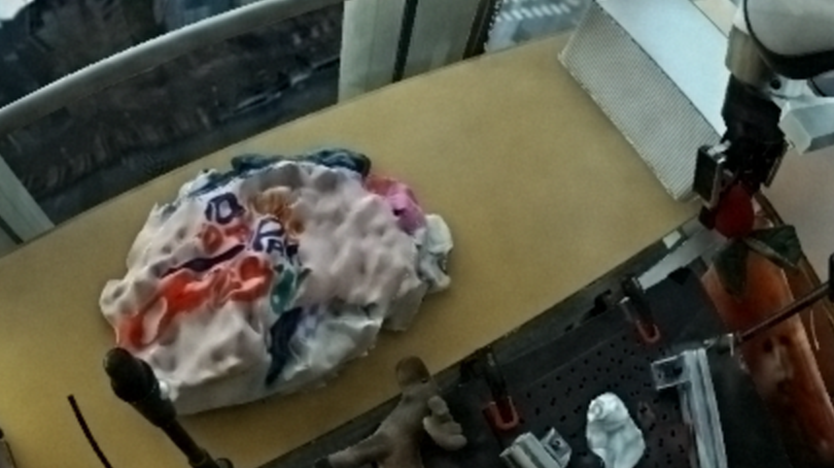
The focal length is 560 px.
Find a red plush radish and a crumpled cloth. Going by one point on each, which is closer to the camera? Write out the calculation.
Red plush radish: at (728, 224), depth ≈ 50.4 cm
Crumpled cloth: at (302, 354), depth ≈ 65.4 cm
Depths: 50.4 < 65.4
Closer: red plush radish
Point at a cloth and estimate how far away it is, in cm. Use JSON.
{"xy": [203, 177], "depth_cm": 74.8}
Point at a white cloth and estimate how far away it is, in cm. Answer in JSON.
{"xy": [605, 443], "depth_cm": 66.4}
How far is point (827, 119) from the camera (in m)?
0.353
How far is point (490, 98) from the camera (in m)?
0.911
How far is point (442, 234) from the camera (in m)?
0.775
